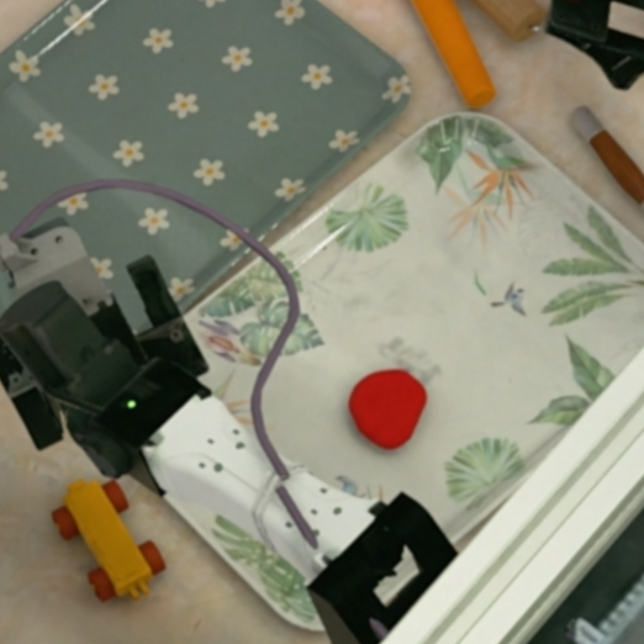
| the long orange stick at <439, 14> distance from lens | 2.54 meters |
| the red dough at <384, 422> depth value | 2.35 meters |
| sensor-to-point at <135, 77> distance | 2.56 meters |
